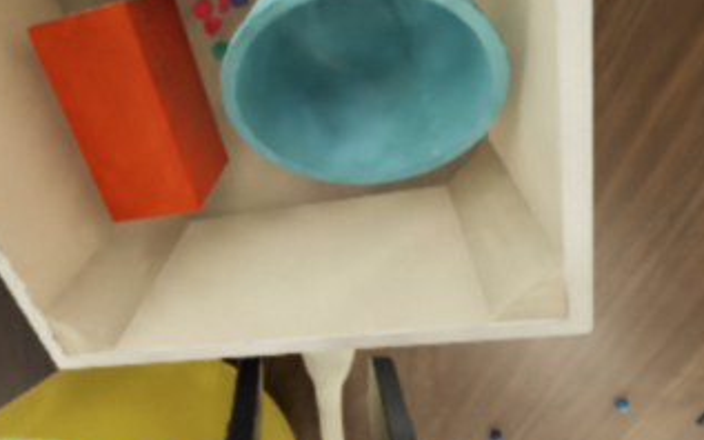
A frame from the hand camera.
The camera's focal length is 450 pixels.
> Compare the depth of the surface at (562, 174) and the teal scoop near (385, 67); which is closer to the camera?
The surface at (562, 174) is nearer.
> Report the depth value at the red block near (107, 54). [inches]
Approximately 3.8 in.
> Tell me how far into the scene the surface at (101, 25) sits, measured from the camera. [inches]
Its depth is about 3.7 in.
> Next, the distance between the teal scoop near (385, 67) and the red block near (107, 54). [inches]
They're about 3.0 in apart.
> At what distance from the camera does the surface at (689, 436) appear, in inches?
Roughly 8.9 in from the viewpoint.
